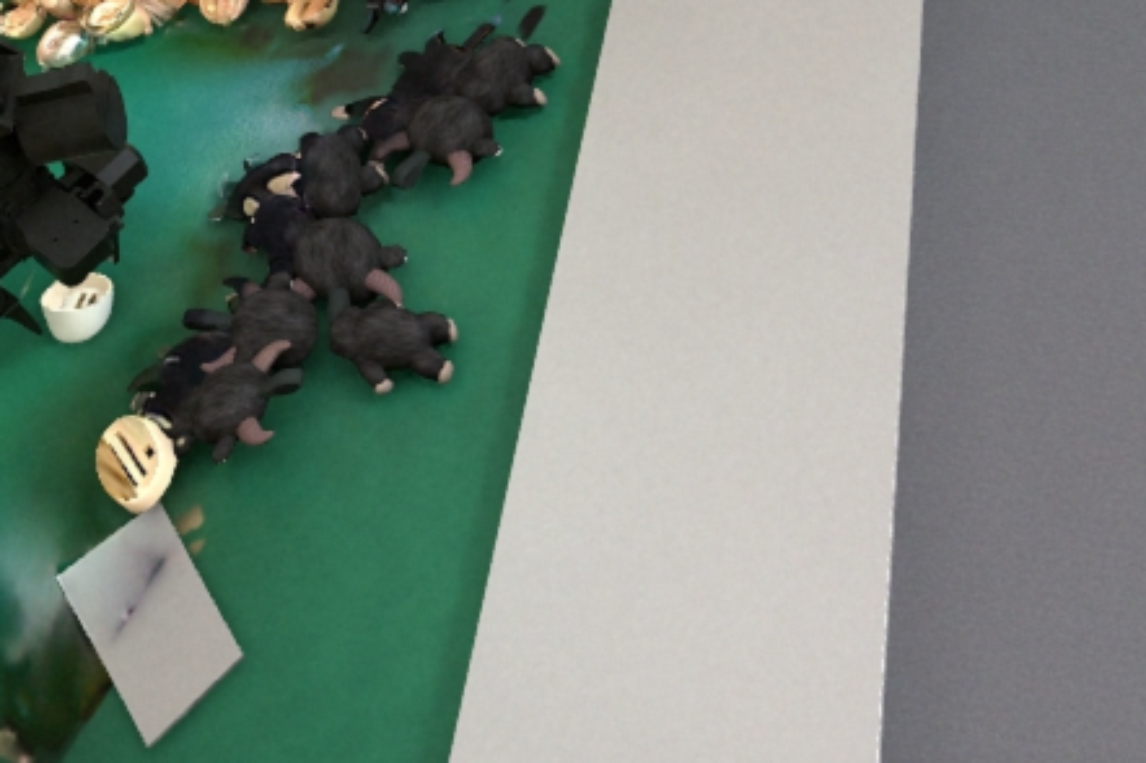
A grasp on the light grey slab requires a jaw opening of about 8.3 cm.
The estimated distance from the plush bull at (221, 421) to the slotted plastic container at (71, 320) is 19.8 cm.
Of the light grey slab and the slotted plastic container at (71, 320), the one with the larger depth is the slotted plastic container.
